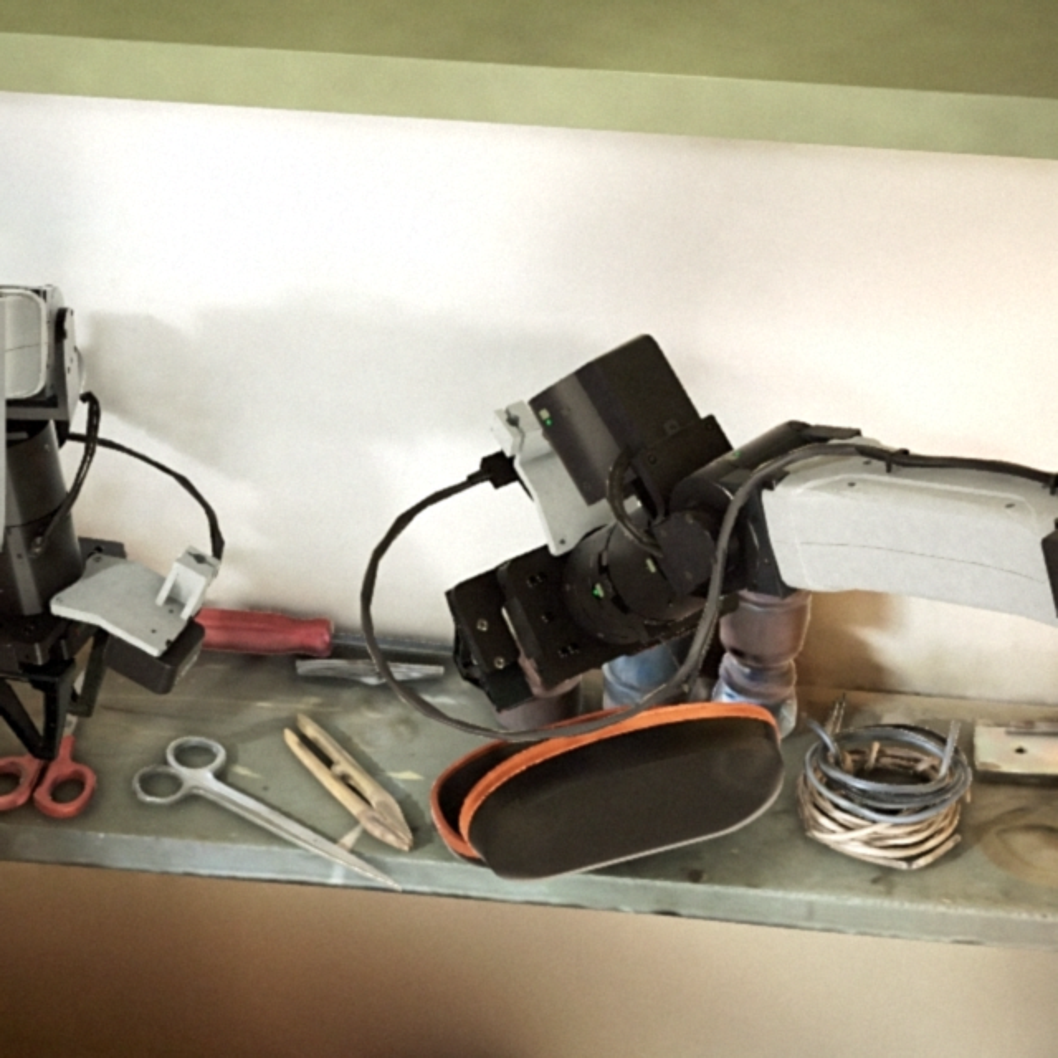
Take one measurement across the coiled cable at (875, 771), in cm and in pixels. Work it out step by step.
True size ≈ 9.1 cm
Endpoints: (805, 771), (970, 771)
Size in pixels = 970 - 805 = 165 px
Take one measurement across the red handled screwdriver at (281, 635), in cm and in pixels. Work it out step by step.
True size ≈ 2.4 cm
Endpoints: (280, 654), (283, 615)
Size in pixels = √((283 - 280)² + (654 - 615)²) = 39 px
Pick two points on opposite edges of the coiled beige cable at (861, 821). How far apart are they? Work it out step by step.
True size ≈ 9.0 cm
Endpoints: (800, 812), (960, 837)
Size in pixels = √((960 - 800)² + (837 - 812)²) = 162 px
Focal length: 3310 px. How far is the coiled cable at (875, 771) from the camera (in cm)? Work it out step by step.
Distance = focal length × true size / size in pixels = 3310 × 9.1 / 165 = 182.6 cm
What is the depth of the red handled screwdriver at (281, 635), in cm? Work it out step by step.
Distance = focal length × true size / size in pixels = 3310 × 2.4 / 39 = 203.7 cm
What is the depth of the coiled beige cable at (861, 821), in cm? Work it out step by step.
Distance = focal length × true size / size in pixels = 3310 × 9.0 / 162 = 183.9 cm
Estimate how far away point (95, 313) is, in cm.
186.3
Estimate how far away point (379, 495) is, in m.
1.91
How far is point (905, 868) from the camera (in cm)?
182.2
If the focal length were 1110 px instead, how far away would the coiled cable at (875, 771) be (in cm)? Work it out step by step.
Distance = focal length × true size / size in pixels = 1110 × 9.1 / 165 = 61.2 cm
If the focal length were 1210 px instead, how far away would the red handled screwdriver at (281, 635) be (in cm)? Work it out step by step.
Distance = focal length × true size / size in pixels = 1210 × 2.4 / 39 = 74.5 cm
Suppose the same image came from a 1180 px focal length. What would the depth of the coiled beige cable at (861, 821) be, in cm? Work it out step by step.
Distance = focal length × true size / size in pixels = 1180 × 9.0 / 162 = 65.6 cm
